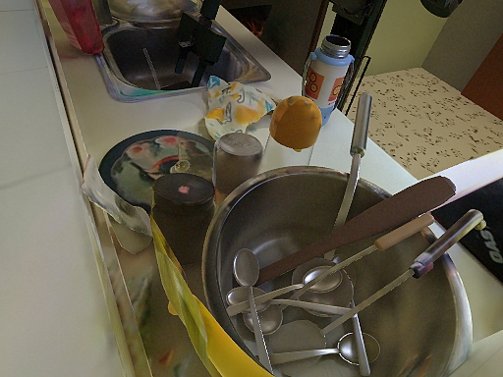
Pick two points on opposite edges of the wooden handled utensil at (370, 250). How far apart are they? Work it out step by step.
Real size ≈ 17.5 cm
Edges: (298, 290), (433, 216)
Size in pixels = √((433 - 298)² + (290 - 216)²) = 154 px
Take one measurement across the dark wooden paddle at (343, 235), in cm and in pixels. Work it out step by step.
Real size ≈ 26.3 cm
Edges: (257, 279), (452, 182)
Size in pixels = √((452 - 257)² + (279 - 182)²) = 218 px
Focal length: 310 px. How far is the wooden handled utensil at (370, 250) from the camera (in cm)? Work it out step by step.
Distance = focal length · real size / size in pixels = 310 · 17.5 / 154 = 35.2 cm
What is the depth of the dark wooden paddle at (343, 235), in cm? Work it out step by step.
Distance = focal length · real size / size in pixels = 310 · 26.3 / 218 = 37.4 cm
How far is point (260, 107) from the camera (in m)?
0.64
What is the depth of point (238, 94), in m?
0.65
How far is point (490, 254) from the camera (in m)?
0.49
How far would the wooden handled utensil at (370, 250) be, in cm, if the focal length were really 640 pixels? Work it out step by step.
Distance = focal length · real size / size in pixels = 640 · 17.5 / 154 = 72.7 cm
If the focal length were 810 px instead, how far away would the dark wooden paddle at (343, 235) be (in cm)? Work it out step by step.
Distance = focal length · real size / size in pixels = 810 · 26.3 / 218 = 97.7 cm
